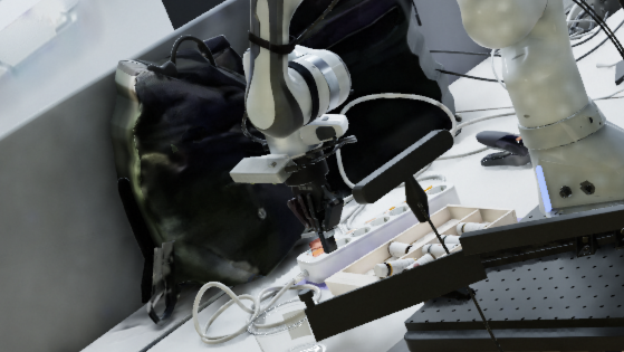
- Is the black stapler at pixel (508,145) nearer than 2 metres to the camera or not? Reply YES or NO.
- NO
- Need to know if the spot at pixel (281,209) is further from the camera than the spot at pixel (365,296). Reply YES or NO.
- YES
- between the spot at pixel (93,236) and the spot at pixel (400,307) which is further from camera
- The spot at pixel (93,236)
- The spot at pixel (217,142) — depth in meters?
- 4.09 metres
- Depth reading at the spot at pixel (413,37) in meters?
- 4.55 metres
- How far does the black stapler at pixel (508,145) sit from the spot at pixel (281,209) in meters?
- 0.42 metres
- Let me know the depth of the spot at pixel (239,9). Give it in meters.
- 4.42 metres
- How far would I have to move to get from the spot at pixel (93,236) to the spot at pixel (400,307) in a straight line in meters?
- 1.09 metres
